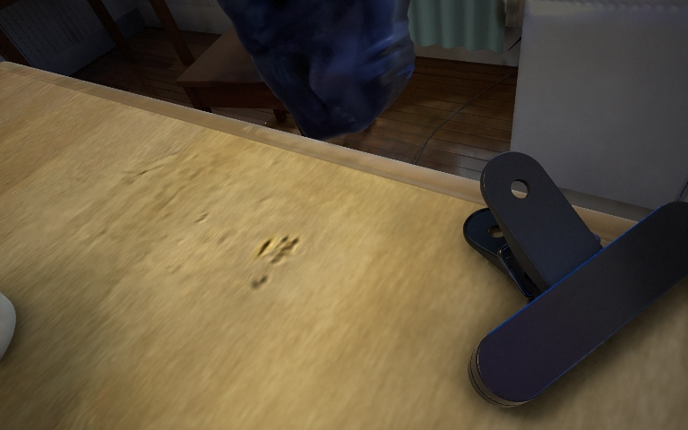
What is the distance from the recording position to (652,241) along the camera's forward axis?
4.78 inches

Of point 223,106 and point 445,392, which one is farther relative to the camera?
point 223,106

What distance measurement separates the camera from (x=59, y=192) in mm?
231

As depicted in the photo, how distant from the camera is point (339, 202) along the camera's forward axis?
18.1 cm

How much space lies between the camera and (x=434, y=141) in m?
1.56

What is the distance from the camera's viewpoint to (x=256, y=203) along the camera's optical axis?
191 millimetres

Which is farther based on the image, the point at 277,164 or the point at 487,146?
the point at 487,146

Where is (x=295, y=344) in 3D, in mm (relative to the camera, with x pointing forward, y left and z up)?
(141, 16, -44)

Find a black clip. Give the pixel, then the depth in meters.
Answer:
[527, 354], 0.109 meters

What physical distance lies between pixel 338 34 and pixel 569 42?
1.726 ft

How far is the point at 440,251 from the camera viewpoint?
154 mm

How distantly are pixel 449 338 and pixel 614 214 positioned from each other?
4.161 ft

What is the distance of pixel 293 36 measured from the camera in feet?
3.30

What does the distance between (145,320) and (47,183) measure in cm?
13.6

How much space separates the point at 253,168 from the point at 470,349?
133mm

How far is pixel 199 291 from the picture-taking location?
16.5cm

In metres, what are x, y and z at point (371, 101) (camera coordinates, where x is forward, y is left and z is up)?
(1.033, -0.068, 0.280)

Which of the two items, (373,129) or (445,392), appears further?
(373,129)
